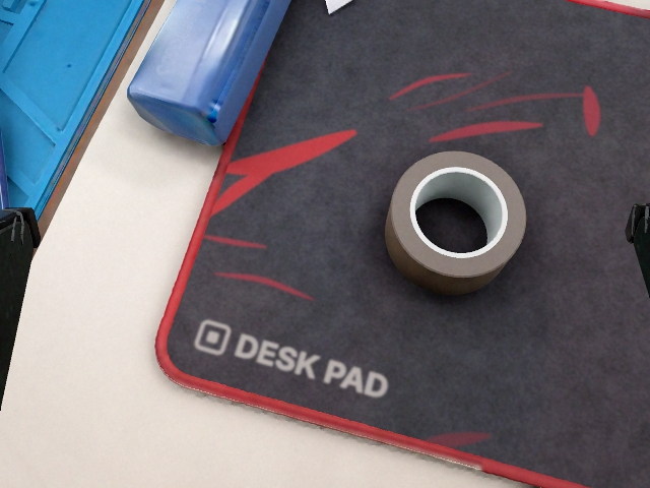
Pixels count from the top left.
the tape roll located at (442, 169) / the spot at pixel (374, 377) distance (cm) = 8.1
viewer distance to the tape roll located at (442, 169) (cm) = 27.4
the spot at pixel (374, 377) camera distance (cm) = 27.4
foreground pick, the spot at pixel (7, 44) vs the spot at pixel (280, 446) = spot at pixel (280, 446)
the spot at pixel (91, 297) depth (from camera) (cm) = 28.6
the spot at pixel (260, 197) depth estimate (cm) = 29.6
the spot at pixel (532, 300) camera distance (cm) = 28.4
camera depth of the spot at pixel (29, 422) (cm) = 27.0
